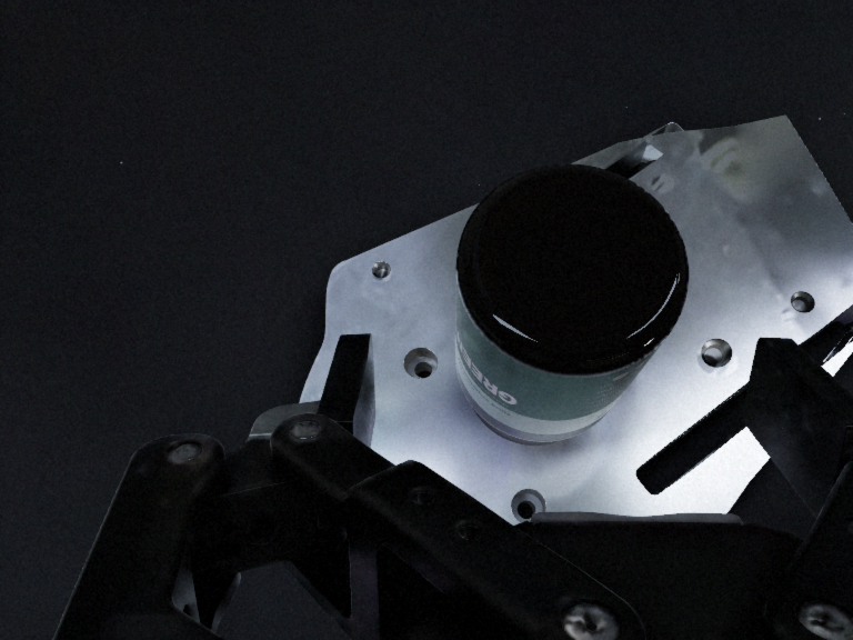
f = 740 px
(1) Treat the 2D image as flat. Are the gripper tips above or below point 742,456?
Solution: The gripper tips appear above point 742,456 in the 2D image.
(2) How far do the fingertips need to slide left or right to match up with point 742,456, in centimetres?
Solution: Something like 9.3 centimetres right.
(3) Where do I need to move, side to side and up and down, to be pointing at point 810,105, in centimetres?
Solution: About 16.4 centimetres right and 2.5 centimetres up.
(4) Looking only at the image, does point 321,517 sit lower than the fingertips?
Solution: Yes.
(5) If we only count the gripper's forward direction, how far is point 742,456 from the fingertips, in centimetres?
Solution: 8.5 centimetres along the approach axis.
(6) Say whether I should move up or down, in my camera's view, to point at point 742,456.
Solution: Move down in the image.
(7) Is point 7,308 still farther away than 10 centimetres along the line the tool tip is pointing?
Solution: Yes.
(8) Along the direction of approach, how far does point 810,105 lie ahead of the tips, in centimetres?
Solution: About 23.0 centimetres along the axis.
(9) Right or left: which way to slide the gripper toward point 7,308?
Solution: Left.
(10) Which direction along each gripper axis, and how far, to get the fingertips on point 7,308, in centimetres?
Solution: Move 22.9 centimetres left, 5.9 centimetres down and 16.2 centimetres forward.
